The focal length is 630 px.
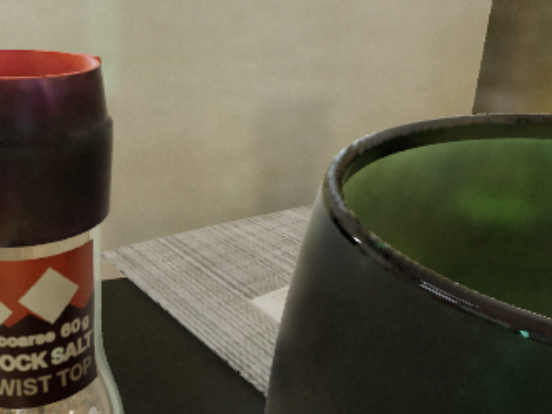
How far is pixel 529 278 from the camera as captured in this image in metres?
0.156

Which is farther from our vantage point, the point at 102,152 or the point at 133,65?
the point at 133,65

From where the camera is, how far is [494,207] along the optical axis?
14.6 cm

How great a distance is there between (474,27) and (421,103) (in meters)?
0.065

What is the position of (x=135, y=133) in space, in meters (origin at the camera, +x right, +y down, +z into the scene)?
(-0.089, -0.047, 0.391)

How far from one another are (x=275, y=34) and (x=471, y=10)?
0.149 meters

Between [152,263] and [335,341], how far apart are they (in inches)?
8.90

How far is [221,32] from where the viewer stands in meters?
0.388

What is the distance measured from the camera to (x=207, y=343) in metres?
0.243

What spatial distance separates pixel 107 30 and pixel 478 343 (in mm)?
340

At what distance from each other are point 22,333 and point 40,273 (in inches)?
0.59

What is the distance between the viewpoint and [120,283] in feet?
0.932

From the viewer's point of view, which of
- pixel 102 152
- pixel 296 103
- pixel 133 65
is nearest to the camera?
pixel 102 152

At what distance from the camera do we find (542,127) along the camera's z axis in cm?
13.3

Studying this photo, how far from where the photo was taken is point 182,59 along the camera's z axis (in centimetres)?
38.5

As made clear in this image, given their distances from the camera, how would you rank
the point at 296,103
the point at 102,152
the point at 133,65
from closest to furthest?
the point at 102,152
the point at 133,65
the point at 296,103

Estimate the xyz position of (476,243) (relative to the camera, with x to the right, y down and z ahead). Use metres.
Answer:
(0.047, 0.008, 0.152)

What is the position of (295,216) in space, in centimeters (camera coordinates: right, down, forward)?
(1.0, 0.5, 37.0)

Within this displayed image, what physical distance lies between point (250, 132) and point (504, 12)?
36.8 centimetres

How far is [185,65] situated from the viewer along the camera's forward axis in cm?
38.7

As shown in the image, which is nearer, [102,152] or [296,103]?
[102,152]

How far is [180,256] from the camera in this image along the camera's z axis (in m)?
0.308
